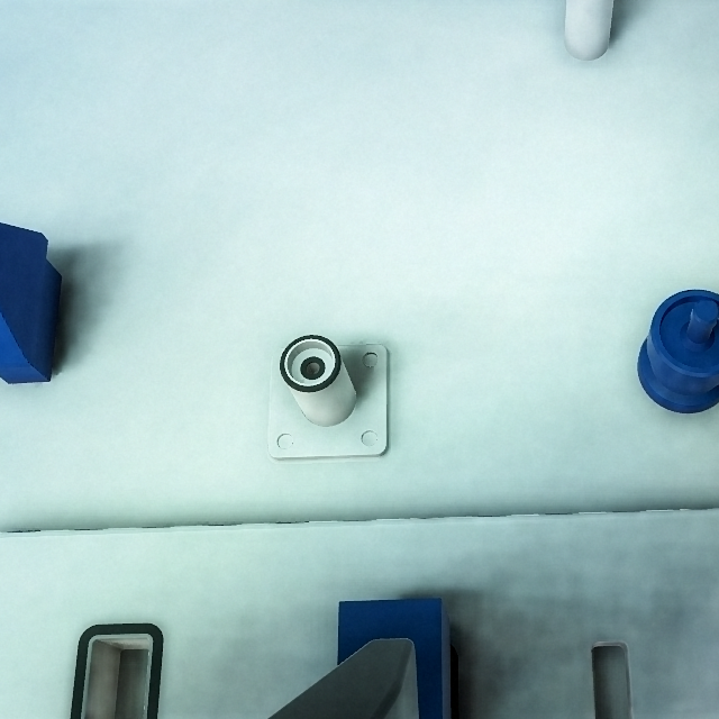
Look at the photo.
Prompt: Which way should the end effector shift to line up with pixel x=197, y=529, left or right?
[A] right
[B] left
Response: [B]

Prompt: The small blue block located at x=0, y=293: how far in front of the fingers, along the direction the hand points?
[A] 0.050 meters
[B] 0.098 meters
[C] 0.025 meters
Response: [A]

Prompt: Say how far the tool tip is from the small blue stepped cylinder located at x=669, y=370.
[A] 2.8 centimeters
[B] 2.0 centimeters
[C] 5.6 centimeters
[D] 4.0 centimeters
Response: [C]

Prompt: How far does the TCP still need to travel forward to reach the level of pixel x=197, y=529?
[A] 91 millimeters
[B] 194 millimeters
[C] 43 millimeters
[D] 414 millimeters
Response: [C]

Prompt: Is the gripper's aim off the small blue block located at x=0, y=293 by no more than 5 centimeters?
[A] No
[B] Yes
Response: [A]

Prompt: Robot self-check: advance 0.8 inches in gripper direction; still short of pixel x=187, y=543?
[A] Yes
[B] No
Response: [A]

